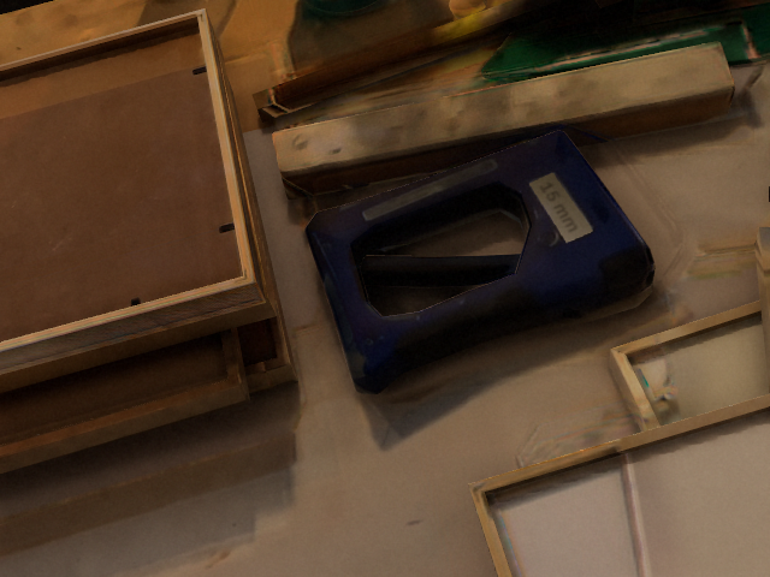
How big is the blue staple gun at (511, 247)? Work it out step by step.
Real span ≈ 18.2 cm
Edges: (329, 308), (622, 210)
Span in pixels = √((622 - 329)² + (308 - 210)²) = 309 px
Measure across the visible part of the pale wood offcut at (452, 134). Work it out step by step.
Real span ≈ 29.3 cm
Edges: (279, 170), (732, 78)
Span in pixels = √((732 - 279)² + (170 - 78)²) = 462 px
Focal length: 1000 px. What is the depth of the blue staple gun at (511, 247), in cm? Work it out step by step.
Distance from the camera = focal length · real span / span in pixels = 1000 · 18.2 / 309 = 58.9 cm
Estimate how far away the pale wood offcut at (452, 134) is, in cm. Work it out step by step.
Distance from the camera = focal length · real span / span in pixels = 1000 · 29.3 / 462 = 63.4 cm
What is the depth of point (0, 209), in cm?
60.1
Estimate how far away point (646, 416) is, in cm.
52.6
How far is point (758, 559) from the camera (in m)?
0.450
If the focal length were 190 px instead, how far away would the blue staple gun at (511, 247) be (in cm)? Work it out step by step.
Distance from the camera = focal length · real span / span in pixels = 190 · 18.2 / 309 = 11.2 cm
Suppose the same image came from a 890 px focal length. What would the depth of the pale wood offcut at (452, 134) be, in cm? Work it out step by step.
Distance from the camera = focal length · real span / span in pixels = 890 · 29.3 / 462 = 56.4 cm
